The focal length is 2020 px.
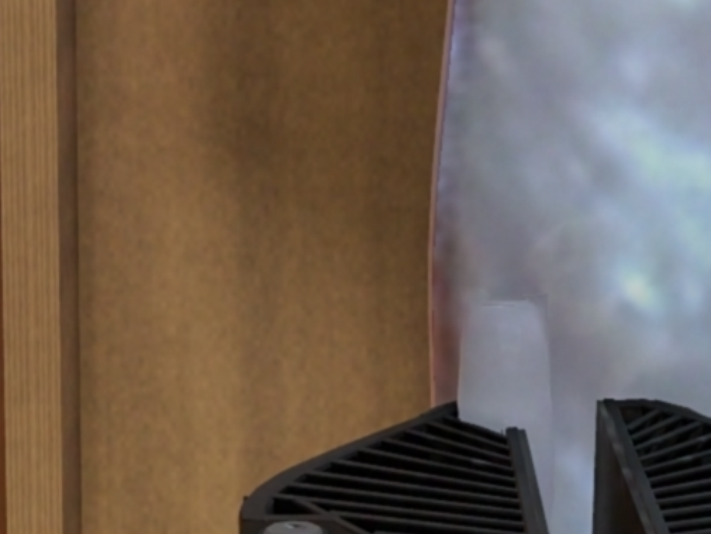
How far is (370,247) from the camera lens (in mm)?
303

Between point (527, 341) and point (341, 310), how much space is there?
0.115 meters

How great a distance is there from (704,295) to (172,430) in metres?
0.130

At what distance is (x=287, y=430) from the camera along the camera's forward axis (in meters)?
0.308

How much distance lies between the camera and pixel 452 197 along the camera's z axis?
0.198 meters

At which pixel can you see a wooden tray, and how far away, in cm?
(35, 443), 29.2 cm

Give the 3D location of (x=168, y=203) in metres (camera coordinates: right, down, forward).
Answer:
(-0.028, -0.009, 0.303)

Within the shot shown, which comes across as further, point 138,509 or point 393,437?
point 138,509

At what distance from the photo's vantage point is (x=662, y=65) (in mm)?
196

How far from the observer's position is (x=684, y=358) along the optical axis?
19.8 centimetres

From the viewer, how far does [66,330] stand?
0.295 meters

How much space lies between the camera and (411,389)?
1.005 feet

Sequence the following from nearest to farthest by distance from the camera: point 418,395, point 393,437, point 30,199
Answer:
point 393,437 < point 30,199 < point 418,395

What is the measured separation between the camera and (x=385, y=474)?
175 mm

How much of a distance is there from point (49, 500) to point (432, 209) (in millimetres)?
109

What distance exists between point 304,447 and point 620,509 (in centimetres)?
13.6

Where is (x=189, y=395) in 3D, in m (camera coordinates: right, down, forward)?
(-0.025, 0.019, 0.308)

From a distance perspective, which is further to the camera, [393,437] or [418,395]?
[418,395]
